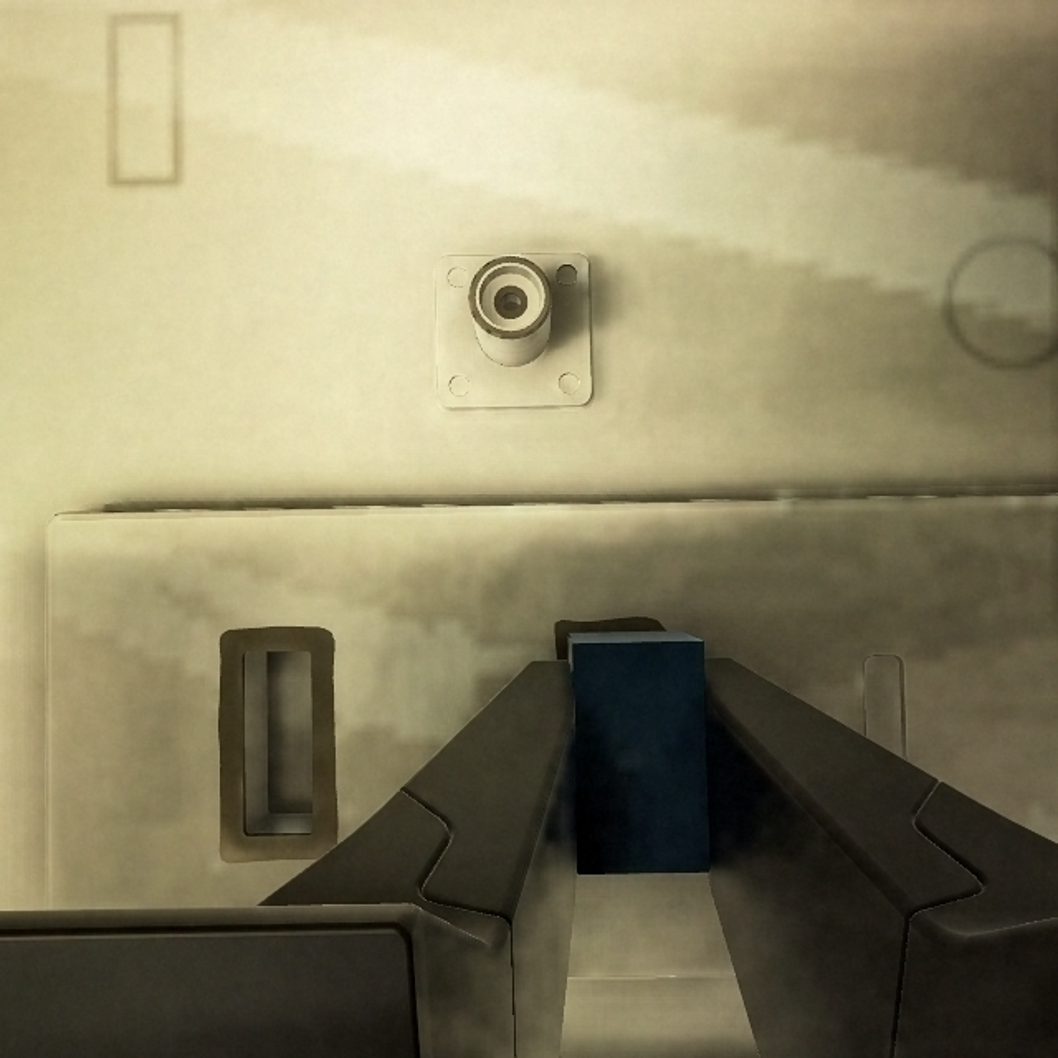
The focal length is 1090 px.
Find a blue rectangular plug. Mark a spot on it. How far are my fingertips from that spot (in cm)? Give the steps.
Where the fingertips would meet: pixel (617, 709), depth ≈ 11.2 cm
Blue rectangular plug: pixel (662, 791), depth ≈ 9.9 cm
Ahead = object depth - fingertip depth = 9.9 - 11.2 = -1.3 cm
Right of the fingertips ≈ 0.3 cm
Down from the fingertips ≈ 0.5 cm
Distance = √(ahead² + right² + down²) = √((-1.3)² + 0.3² + 0.5²) = 1.4 cm
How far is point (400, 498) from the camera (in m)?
0.12
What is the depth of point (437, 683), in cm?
11.6
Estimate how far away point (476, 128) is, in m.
0.13
